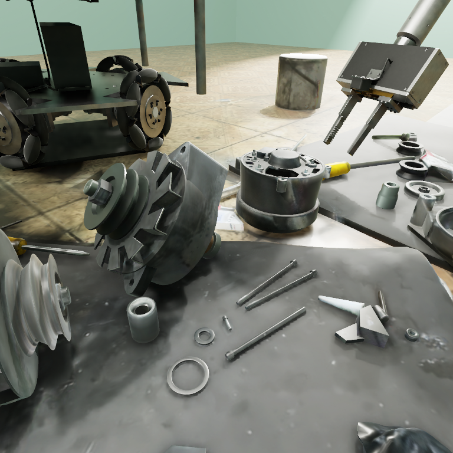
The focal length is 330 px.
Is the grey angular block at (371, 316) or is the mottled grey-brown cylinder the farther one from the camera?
the mottled grey-brown cylinder
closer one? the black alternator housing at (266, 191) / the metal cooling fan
the metal cooling fan
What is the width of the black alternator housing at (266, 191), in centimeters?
12.7 cm
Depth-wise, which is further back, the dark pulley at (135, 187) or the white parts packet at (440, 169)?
the white parts packet
